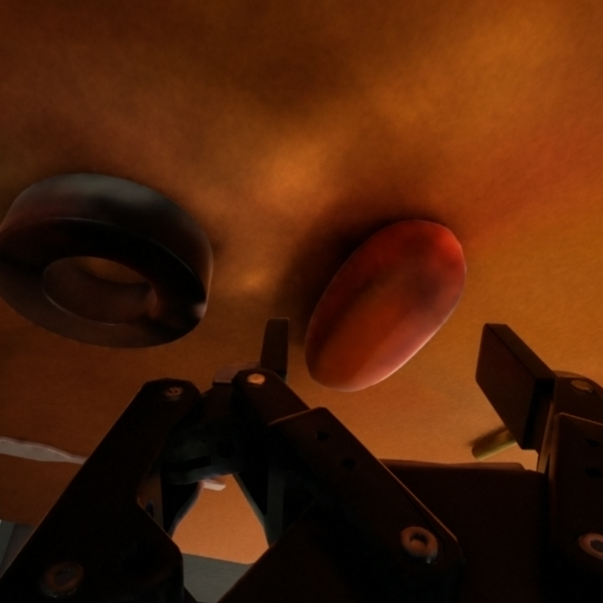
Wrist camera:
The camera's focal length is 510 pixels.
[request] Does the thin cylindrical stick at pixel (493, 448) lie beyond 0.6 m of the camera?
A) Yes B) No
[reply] B) No
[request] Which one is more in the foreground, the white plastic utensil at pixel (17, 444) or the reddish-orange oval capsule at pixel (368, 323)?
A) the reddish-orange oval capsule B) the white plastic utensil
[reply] A) the reddish-orange oval capsule
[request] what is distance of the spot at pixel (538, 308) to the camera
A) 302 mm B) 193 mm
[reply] B) 193 mm
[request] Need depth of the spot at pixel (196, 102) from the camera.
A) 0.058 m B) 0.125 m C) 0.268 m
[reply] B) 0.125 m
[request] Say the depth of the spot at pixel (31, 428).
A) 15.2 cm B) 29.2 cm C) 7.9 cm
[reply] B) 29.2 cm
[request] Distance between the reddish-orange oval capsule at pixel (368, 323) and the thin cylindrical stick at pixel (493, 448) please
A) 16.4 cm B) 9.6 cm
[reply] A) 16.4 cm
